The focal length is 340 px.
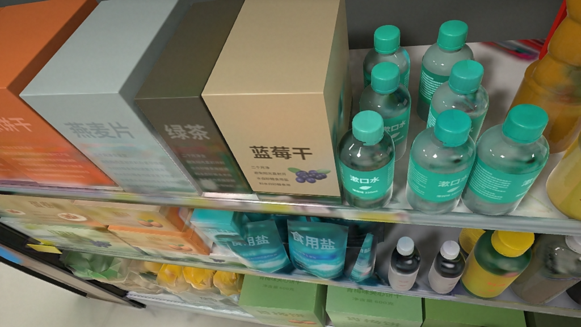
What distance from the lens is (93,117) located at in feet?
1.35

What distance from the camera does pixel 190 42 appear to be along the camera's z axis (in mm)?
423

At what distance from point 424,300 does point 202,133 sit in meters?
0.76

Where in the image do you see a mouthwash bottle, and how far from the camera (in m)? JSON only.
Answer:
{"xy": [369, 143], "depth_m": 0.373}

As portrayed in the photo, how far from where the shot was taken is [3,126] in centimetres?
46.8

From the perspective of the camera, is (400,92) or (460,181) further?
(400,92)

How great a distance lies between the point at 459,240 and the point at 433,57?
453mm

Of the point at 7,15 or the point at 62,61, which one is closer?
the point at 62,61

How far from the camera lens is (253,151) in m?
0.41

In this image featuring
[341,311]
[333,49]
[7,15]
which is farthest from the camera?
[341,311]

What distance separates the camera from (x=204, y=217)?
65.4 centimetres

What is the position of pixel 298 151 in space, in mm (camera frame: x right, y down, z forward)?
(9, -13, 395)

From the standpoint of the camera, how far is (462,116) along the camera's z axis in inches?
13.50

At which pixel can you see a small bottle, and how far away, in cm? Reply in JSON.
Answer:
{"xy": [451, 265], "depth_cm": 61.1}

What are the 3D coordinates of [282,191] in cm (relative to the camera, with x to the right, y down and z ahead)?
(-1.1, 3.8, 47.7)

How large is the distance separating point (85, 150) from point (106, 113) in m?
0.12

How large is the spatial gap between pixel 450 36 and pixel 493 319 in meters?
0.72

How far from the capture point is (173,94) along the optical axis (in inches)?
14.47

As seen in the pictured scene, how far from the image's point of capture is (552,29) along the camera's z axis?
404 millimetres
